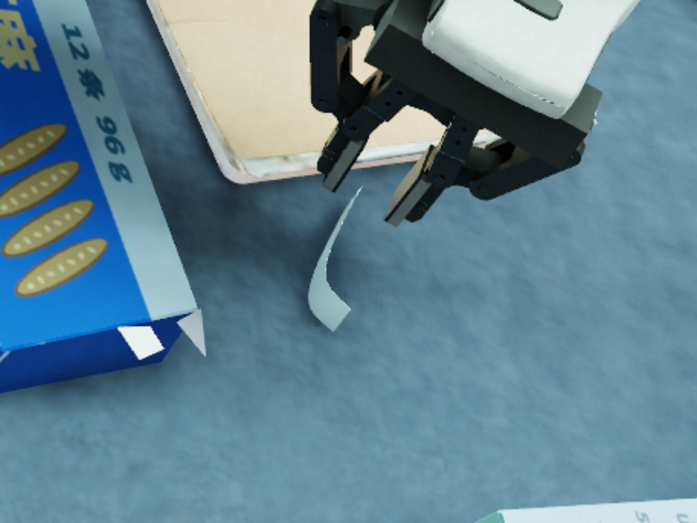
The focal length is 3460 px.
Question: The point at [101, 403] is how far from the camera, in meters? A rough figure will do.
Answer: approx. 1.5 m

Question: Give me the direct distance from the pale strip near [322, 302] to the point at [473, 275]. In meters, please. A rough figure will do.
Answer: approx. 0.1 m

Question: how far is it the point at [610, 163] to the blue cookie box near [32, 104]
In meters, please. A rough figure will do.
Answer: approx. 0.3 m

Question: Compute the depth of the blue cookie box near [32, 104] in camera coordinates. In meters, please. A rough figure will do.
Answer: approx. 1.5 m

Question: How far from the camera would you say the pale strip near [322, 302] is, in meters? A rough figure will do.
Answer: approx. 1.5 m

Question: Camera distance of the point at [610, 163], in meters? A rough figure will do.
Answer: approx. 1.7 m

Question: In this picture, how far from the camera is the point at [571, 191], in meters? A rough figure will do.
Answer: approx. 1.6 m

Question: What distance is the point at [270, 235] from the camera at, in meters? A rough figure will do.
Answer: approx. 1.6 m

